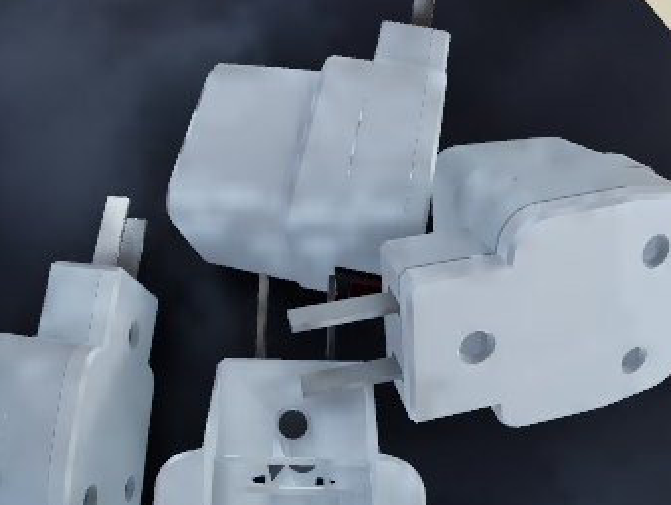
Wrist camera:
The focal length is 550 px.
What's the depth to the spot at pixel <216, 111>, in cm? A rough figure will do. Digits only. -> 10
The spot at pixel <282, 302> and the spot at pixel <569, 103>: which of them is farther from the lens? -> spot at pixel <569, 103>
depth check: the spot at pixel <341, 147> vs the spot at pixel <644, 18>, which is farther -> spot at pixel <644, 18>
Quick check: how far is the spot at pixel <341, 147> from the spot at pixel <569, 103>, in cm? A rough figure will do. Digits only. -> 10
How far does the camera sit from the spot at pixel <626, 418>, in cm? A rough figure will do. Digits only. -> 13
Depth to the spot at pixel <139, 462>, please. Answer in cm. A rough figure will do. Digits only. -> 11
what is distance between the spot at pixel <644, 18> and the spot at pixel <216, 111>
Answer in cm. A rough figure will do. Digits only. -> 17
